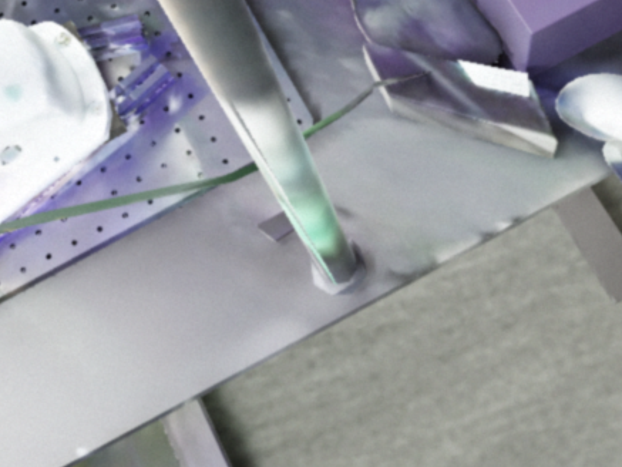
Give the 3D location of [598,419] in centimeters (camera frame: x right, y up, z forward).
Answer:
(50.3, -32.5, 155.6)

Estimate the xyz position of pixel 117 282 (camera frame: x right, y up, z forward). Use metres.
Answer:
(-0.172, -0.044, 0.824)

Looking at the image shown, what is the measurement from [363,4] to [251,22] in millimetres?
469

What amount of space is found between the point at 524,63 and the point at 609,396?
951mm

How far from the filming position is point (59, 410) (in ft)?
2.622

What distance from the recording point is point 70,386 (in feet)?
2.637

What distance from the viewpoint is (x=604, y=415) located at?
1.556 m

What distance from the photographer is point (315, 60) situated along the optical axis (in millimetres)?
858

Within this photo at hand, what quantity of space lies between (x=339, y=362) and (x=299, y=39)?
90.1cm

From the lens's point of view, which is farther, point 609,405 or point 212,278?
point 609,405

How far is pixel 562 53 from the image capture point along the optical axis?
799mm

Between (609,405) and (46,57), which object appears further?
(609,405)

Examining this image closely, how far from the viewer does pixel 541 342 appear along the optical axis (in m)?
1.609

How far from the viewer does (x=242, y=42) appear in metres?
0.389

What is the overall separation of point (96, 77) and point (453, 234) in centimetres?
35.1

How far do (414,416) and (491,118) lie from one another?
944 millimetres

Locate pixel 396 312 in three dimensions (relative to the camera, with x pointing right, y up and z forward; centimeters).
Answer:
(15.9, -14.6, 166.8)

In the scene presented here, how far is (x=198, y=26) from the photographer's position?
36.6cm

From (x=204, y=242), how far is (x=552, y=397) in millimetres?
963

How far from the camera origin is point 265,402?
1.662 meters

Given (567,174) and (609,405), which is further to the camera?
(609,405)
